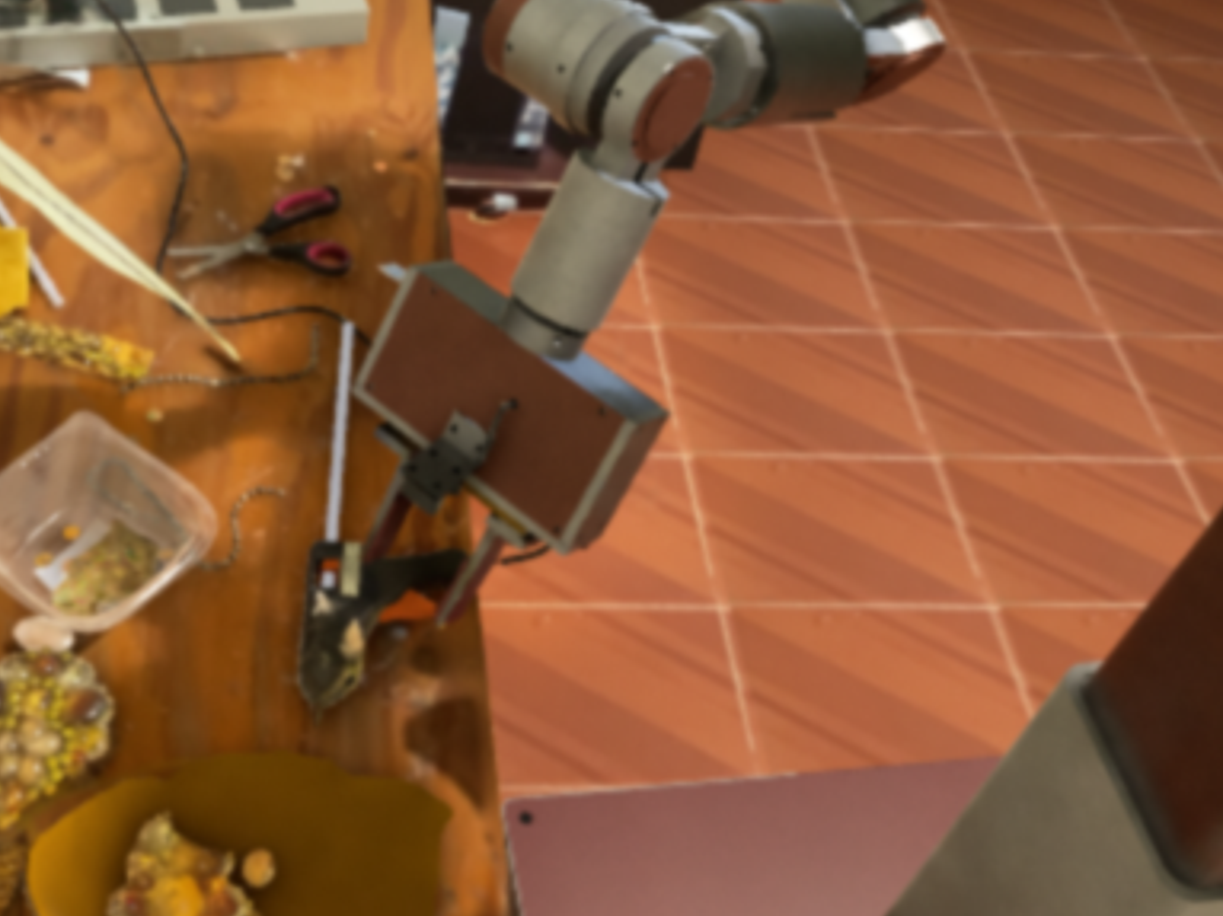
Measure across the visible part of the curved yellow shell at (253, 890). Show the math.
Physical size ≈ 21.5 cm
Opposite edges: (23, 890), (433, 890)
Size in the image = 433 - 23 = 410 px
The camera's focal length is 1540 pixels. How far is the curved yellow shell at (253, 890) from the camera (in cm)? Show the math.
Distance from the camera = focal length · physical size / size in the image = 1540 · 21.5 / 410 = 80.8 cm
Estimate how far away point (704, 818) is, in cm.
142.6
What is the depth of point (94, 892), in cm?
79.5
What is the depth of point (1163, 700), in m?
0.823
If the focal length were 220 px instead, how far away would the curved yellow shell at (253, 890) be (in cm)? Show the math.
Distance from the camera = focal length · physical size / size in the image = 220 · 21.5 / 410 = 11.5 cm
